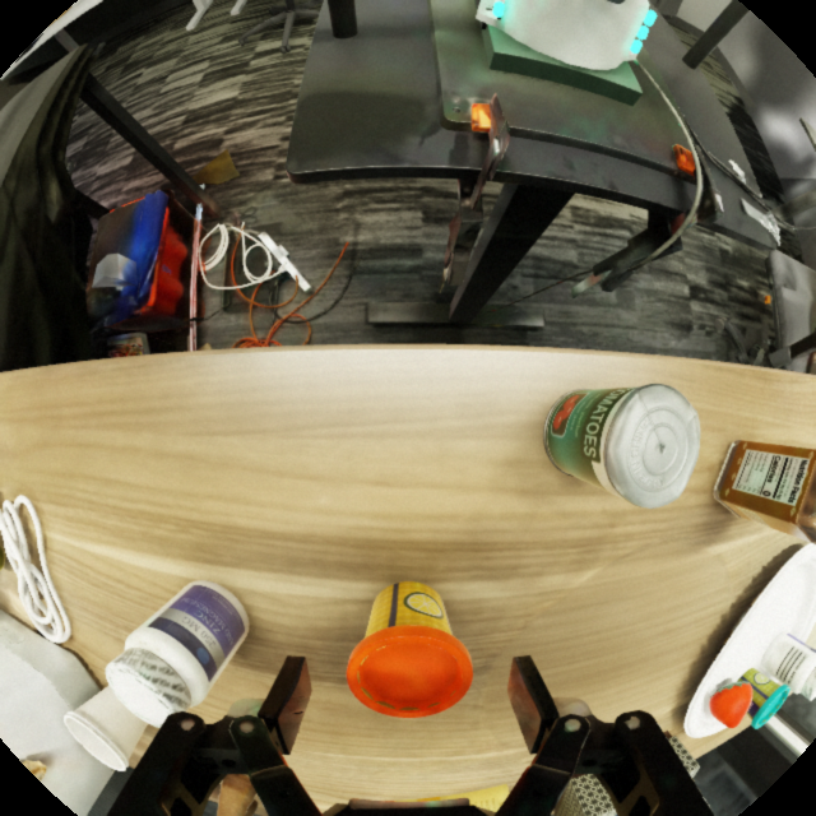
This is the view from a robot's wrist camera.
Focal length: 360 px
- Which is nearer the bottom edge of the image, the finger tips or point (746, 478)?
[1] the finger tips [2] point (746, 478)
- [1]
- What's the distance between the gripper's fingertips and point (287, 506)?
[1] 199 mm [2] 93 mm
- [2]
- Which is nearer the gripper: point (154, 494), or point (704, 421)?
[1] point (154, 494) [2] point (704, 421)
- [1]
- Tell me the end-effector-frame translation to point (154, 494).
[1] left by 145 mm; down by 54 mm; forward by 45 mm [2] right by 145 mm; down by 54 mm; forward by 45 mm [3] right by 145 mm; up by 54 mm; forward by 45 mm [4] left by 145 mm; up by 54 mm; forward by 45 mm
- [4]
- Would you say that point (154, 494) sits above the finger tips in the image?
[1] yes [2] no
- [1]
